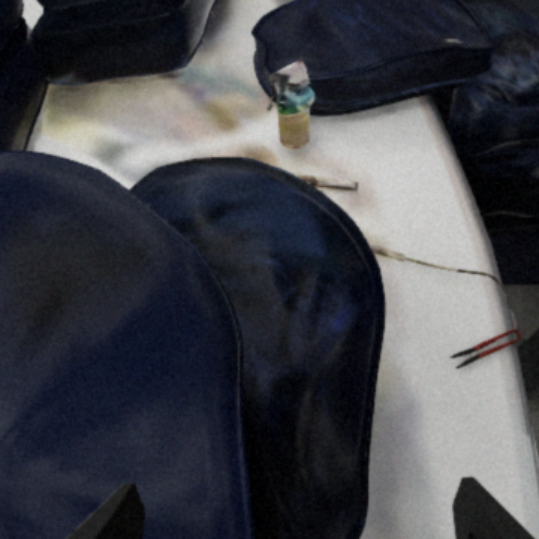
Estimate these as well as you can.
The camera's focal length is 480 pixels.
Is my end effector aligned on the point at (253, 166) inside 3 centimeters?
No
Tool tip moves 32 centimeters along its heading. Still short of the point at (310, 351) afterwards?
No
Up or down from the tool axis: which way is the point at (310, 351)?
Down
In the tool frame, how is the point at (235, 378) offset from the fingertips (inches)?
Left by 1.2 inches, down by 1.6 inches and forward by 4.0 inches
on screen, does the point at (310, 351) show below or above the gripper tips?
Above
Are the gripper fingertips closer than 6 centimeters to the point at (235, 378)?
No
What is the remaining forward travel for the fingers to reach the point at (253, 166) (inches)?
14.4 inches
